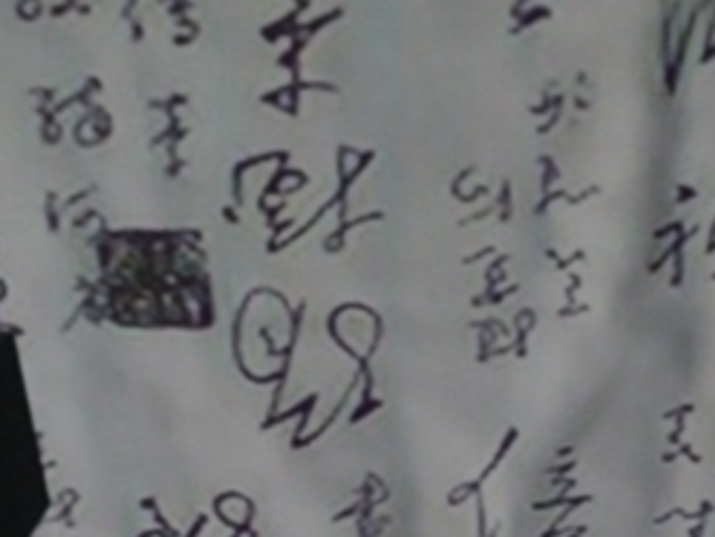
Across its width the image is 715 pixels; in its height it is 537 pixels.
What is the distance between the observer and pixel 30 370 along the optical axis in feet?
1.084

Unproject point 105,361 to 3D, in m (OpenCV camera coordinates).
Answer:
(-0.072, 0.027, 0.326)

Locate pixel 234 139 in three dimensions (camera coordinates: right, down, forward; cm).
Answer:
(-3.2, -3.4, 29.3)

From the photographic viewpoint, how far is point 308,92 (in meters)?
0.285

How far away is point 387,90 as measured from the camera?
0.283 m

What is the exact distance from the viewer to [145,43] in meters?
0.286

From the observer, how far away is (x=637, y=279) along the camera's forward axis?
29.3 centimetres

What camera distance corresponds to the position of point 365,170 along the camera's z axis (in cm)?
29.2

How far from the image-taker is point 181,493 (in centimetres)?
34.4

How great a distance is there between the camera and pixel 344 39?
0.914 feet

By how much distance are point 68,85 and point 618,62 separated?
0.469ft

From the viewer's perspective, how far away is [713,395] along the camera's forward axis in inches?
12.10

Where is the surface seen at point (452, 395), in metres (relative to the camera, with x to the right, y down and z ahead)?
(0.028, 0.037, 0.318)
